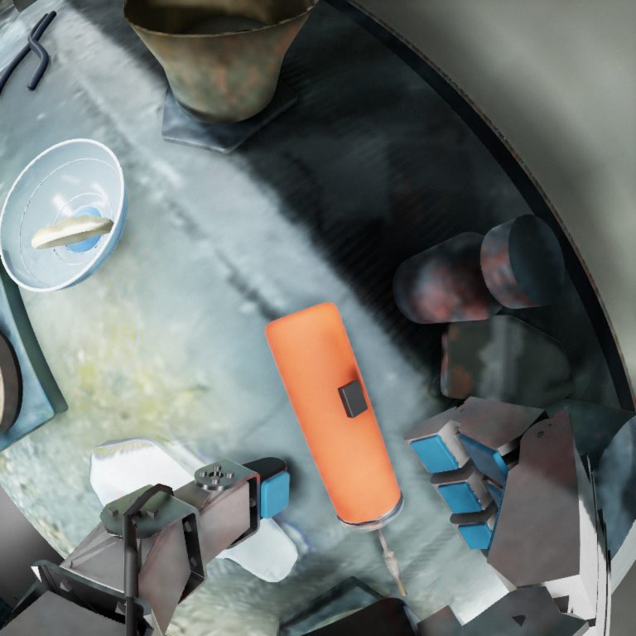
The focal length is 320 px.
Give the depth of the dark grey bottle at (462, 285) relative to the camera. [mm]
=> 126 mm.
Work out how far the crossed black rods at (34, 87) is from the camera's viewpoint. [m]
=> 0.137 m.
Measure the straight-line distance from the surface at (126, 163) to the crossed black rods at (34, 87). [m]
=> 0.142 m.
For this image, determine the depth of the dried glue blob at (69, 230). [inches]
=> 4.2 in.
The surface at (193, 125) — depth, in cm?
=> 16.3 cm.
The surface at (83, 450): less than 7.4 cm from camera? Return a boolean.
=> False
